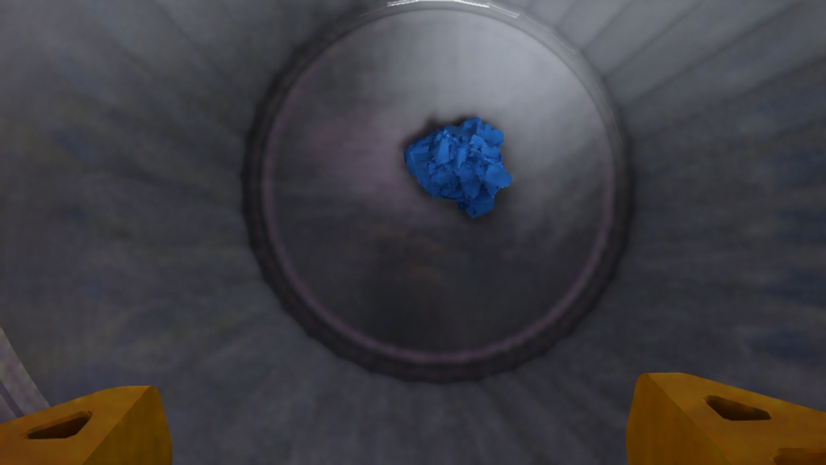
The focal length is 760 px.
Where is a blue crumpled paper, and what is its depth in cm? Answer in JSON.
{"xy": [473, 148], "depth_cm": 34.8}
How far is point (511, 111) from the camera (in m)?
0.381
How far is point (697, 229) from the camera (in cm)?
30.6
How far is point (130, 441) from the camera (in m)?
0.084
